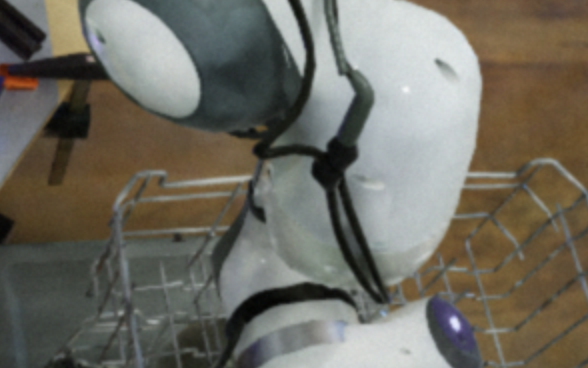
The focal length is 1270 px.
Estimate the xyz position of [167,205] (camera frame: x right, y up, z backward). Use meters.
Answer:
(-0.203, -0.034, -2.032)

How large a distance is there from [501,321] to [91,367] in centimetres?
93.7

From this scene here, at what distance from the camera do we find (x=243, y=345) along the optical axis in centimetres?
91.3

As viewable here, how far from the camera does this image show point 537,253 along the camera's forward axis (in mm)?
2242

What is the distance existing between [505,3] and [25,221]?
108.1 cm

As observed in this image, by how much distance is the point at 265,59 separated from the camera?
1.864 ft

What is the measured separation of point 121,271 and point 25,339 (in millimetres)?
553

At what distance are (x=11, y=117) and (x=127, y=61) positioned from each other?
63.0 cm

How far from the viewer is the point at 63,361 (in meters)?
1.390

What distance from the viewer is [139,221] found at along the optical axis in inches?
78.81

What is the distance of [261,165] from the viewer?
836mm

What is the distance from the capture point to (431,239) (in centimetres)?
69.5

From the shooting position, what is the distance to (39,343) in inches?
64.88

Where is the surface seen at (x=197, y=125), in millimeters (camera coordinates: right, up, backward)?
(-45, 28, -595)

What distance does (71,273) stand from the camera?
5.545ft

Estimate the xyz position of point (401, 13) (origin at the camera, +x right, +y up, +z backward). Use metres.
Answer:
(0.053, 0.085, -0.634)
